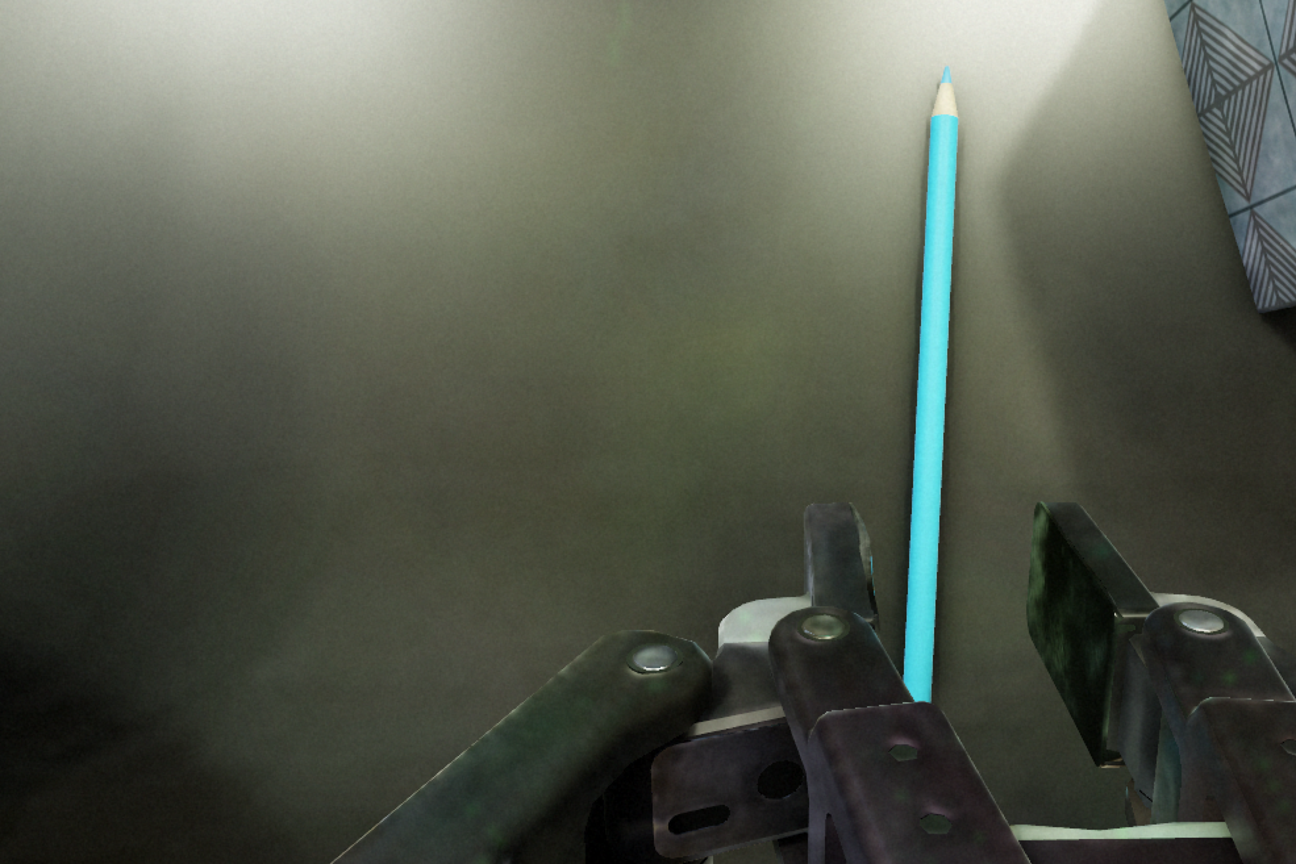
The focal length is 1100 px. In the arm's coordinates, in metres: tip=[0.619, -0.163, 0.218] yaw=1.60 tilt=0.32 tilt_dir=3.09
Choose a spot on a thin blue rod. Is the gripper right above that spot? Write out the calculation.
Thin blue rod: at (945, 211)
Going straight down, the gripper lands at: (842, 514)
Offset right in the image ≈ 0.026 m
Offset up in the image ≈ 0.079 m
Image right, in the arm's axes = (cos(yaw), sin(yaw)) = (cos(1.60), sin(1.60)) = (-0.029, 1.000)
Image up, in the arm's axes = (-sin(yaw), cos(yaw)) = (-1.000, -0.029)
Move = offset right × image right + offset up × image up = 0.026 × (-0.029, 1.000) + 0.079 × (-1.000, -0.029) = (-0.080, 0.024) m
Goal = tip + move = (0.619, -0.163) + (-0.080, 0.024) = (0.539, -0.139) m
Distance to move = √((-0.080)² + 0.024²) = 0.084 m
Lined up (within 0.02 m)? 0.084 ≥ 0.02, so no
